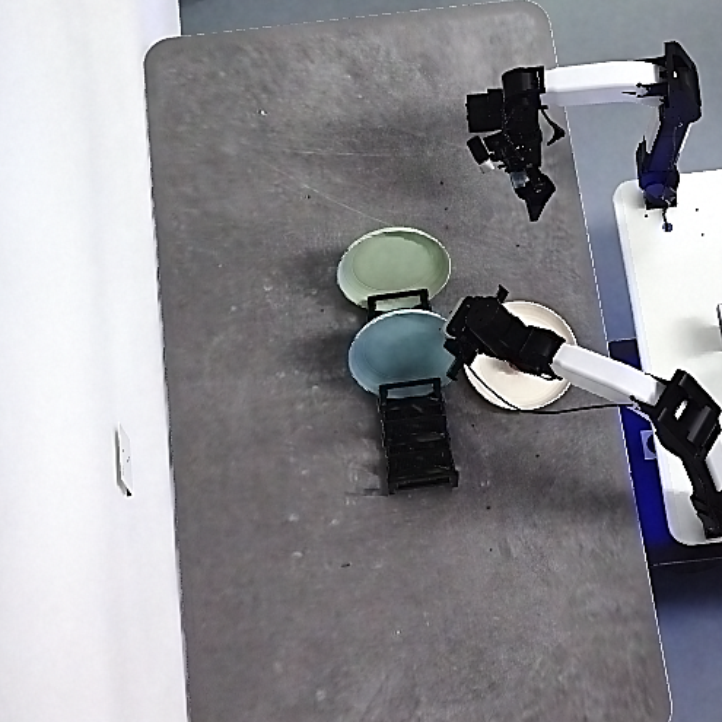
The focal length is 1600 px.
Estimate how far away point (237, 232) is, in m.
2.87
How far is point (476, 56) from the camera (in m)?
2.98
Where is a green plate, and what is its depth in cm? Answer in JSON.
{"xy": [420, 267], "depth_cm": 275.3}
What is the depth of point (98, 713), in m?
1.84
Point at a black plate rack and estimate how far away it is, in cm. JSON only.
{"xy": [412, 447], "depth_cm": 269.9}
